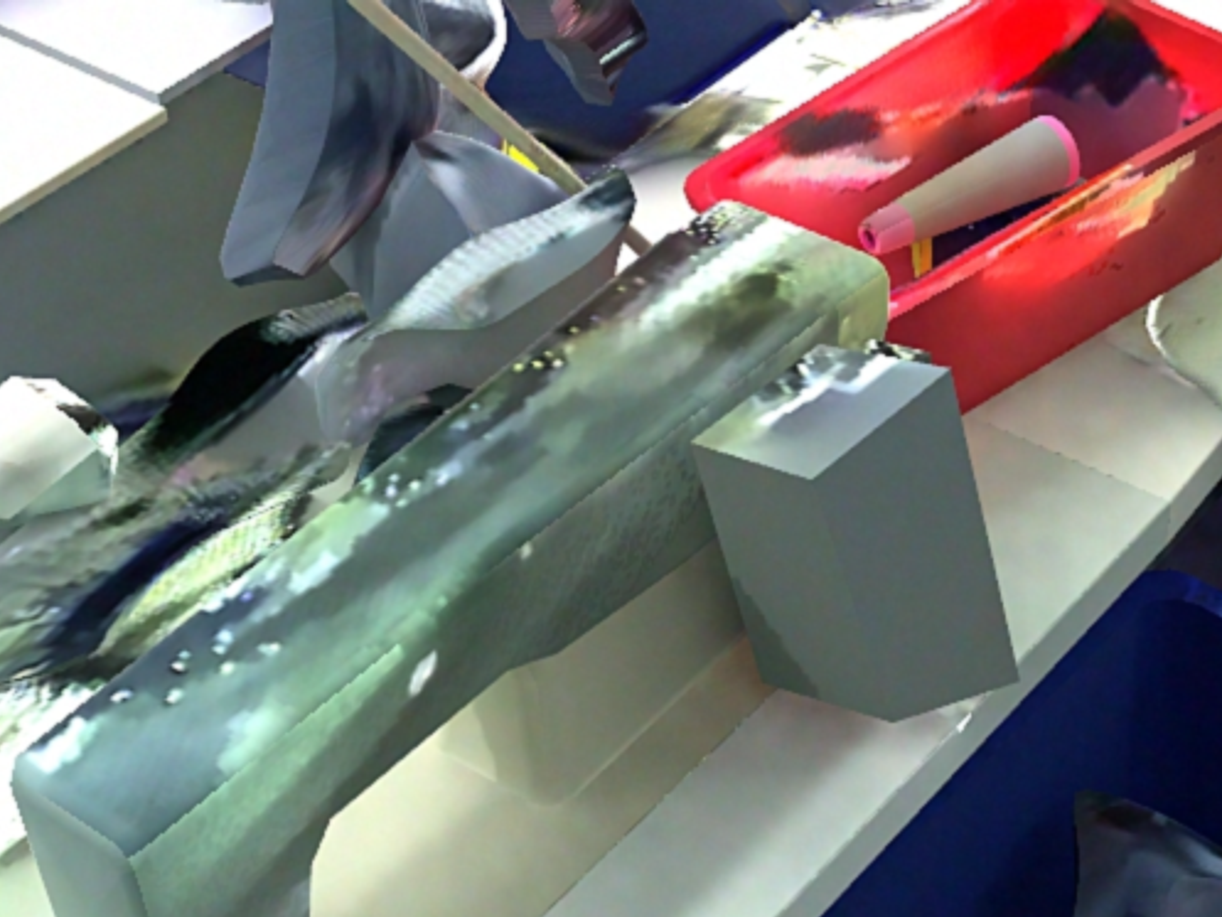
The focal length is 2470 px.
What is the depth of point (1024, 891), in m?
1.704
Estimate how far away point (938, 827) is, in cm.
156.6
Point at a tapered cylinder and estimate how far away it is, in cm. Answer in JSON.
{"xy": [999, 165], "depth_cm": 171.4}
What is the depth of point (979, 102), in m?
1.797
